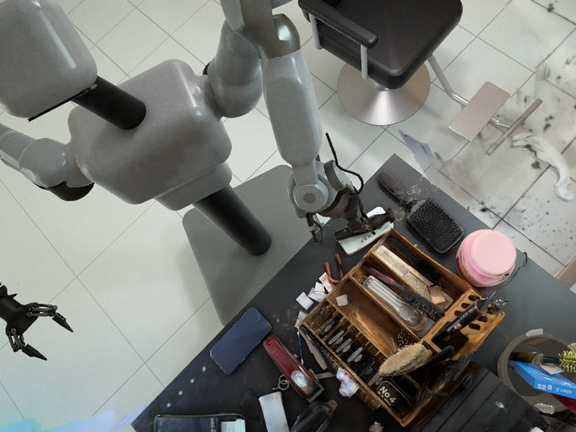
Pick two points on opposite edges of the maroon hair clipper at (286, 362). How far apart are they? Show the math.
Physical size ≈ 17.7 cm
Edge pixels: (264, 340), (319, 395)
Size in pixels = √((319 - 264)² + (395 - 340)²) = 78 px
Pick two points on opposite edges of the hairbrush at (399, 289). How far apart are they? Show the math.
Physical size ≈ 22.4 cm
Edge pixels: (362, 264), (440, 316)
Size in pixels = √((440 - 362)² + (316 - 264)²) = 94 px
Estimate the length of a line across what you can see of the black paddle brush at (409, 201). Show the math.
Physical size ≈ 26.1 cm
Edge pixels: (380, 172), (454, 246)
Size in pixels = √((454 - 380)² + (246 - 172)²) = 105 px
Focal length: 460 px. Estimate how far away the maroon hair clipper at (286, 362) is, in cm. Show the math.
Distance from the camera = focal length · physical size / size in pixels = 460 · 17.7 / 78 = 104.4 cm
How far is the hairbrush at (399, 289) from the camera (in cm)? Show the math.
Distance from the camera = focal length · physical size / size in pixels = 460 · 22.4 / 94 = 109.6 cm
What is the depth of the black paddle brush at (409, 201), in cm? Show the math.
Distance from the camera = focal length · physical size / size in pixels = 460 · 26.1 / 105 = 114.3 cm
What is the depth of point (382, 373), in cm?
91.1
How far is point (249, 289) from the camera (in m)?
1.964
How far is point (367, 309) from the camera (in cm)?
113.3
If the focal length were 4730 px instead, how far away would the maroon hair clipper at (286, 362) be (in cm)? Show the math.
Distance from the camera = focal length · physical size / size in pixels = 4730 · 17.7 / 78 = 1073.3 cm
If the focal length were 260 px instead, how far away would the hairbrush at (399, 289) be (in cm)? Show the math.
Distance from the camera = focal length · physical size / size in pixels = 260 · 22.4 / 94 = 62.0 cm
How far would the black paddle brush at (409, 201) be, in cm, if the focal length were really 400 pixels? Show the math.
Distance from the camera = focal length · physical size / size in pixels = 400 · 26.1 / 105 = 99.4 cm
